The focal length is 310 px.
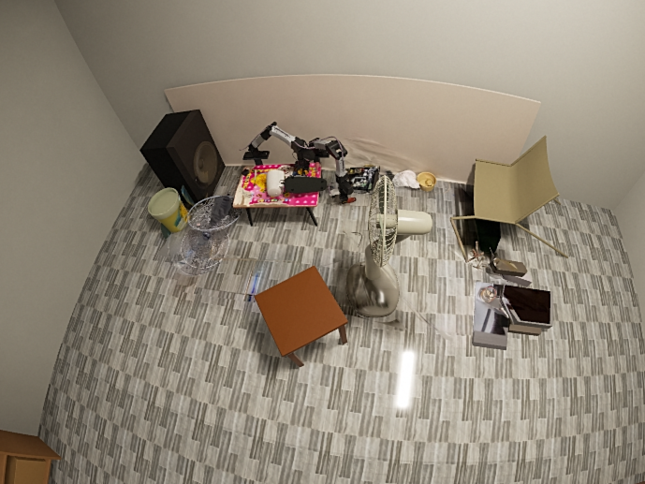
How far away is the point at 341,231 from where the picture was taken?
2283mm

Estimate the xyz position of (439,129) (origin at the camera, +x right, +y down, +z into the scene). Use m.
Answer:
(0.830, -0.804, 2.035)

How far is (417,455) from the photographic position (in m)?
1.43

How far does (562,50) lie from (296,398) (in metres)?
2.66

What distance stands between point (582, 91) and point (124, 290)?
3721 millimetres

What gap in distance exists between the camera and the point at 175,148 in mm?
2035

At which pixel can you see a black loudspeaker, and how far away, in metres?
[189, 155], 2.224 metres

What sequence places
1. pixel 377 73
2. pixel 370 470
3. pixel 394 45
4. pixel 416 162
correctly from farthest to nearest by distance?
pixel 416 162 → pixel 377 73 → pixel 394 45 → pixel 370 470

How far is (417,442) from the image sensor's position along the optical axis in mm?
1472

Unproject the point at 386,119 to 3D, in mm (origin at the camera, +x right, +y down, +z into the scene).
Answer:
(447, -867, 2072)

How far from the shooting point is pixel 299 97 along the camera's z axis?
6.772 feet

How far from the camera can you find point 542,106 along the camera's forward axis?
5.301ft

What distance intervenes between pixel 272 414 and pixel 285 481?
0.43 meters

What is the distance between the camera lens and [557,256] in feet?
6.42

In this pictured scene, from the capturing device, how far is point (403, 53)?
1.63 meters

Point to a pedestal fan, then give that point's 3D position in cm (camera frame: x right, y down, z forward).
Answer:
(374, 285), at (32.9, 27.0, 194.1)

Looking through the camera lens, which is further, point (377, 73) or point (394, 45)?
point (377, 73)

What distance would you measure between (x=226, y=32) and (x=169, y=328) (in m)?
2.07

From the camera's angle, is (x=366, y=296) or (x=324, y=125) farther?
(x=324, y=125)

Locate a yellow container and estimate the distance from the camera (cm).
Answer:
(170, 216), 228.5 cm
